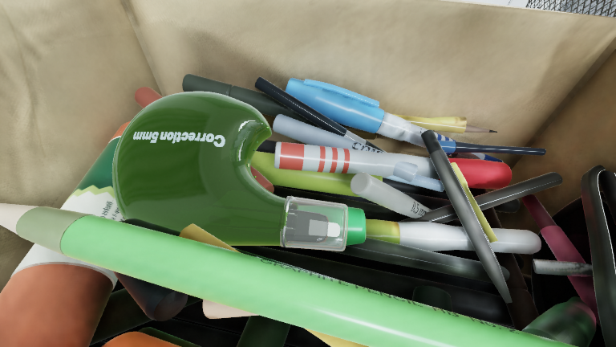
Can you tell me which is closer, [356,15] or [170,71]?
[356,15]

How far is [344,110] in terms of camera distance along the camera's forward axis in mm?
121

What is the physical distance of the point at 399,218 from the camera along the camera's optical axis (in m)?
0.12

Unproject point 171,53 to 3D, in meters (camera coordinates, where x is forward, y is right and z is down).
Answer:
(0.134, -0.075, -0.066)

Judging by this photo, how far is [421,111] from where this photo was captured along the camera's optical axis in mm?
131

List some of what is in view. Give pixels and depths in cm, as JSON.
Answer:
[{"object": "dark green tape dispenser", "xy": [213, 136], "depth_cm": 7.6}, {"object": "green pencil", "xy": [204, 263], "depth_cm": 4.6}, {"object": "red striped white marker", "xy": [326, 157], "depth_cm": 10.5}, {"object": "dark grey pen", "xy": [451, 173], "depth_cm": 10.2}, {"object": "pink marker", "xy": [565, 253], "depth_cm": 8.5}]

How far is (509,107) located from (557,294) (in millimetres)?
84

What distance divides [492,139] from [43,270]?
0.19 m

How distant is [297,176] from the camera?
0.11 m

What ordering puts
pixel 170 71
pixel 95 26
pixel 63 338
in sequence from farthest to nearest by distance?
pixel 170 71 > pixel 95 26 > pixel 63 338

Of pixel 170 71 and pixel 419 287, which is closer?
pixel 419 287

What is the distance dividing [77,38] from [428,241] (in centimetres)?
16.5

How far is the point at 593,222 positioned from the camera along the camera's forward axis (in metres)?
0.07

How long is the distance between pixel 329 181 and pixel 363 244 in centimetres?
3.1

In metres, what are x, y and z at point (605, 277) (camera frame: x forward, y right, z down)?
(0.063, 0.077, 0.027)

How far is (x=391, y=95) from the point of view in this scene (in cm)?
12.9

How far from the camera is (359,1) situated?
105 mm

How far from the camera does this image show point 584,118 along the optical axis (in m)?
0.11
